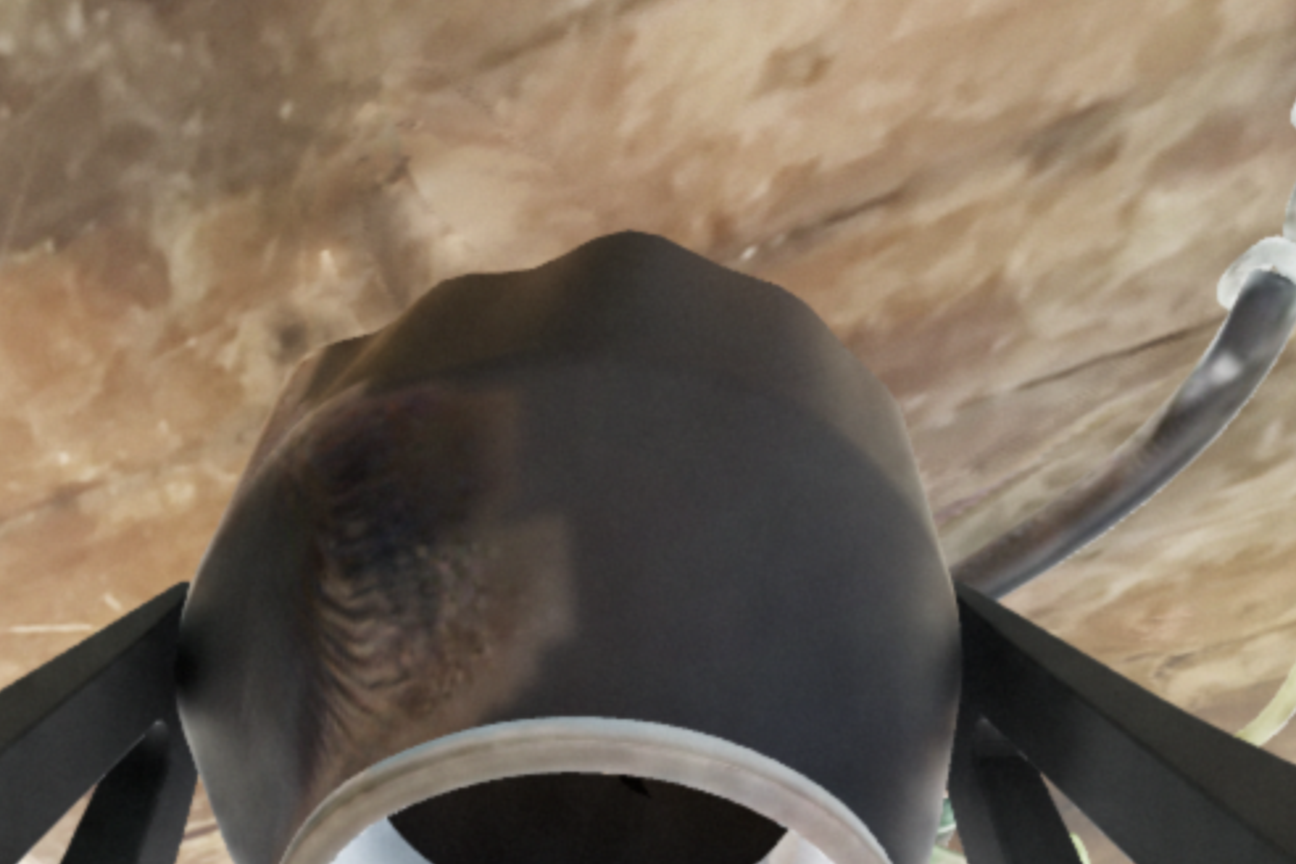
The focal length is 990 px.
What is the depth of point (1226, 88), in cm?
14.3
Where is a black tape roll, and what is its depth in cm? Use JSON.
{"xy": [641, 430], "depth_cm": 8.1}
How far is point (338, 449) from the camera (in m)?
0.085
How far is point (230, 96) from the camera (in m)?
0.142
